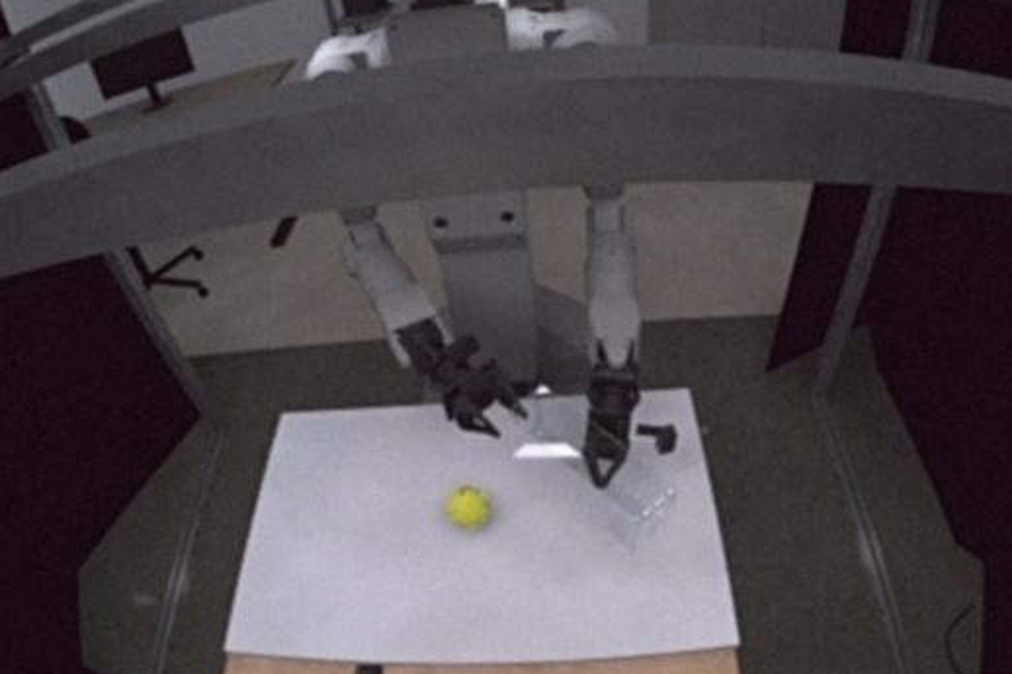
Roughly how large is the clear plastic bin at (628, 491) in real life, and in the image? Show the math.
Actual size: about 26.1 cm
Edges: (515, 405), (663, 529)
Size in pixels = sqrt((663 - 515)^2 + (529 - 405)^2) = 193 px
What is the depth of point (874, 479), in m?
1.691
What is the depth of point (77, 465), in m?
1.642
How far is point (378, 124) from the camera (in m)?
0.261
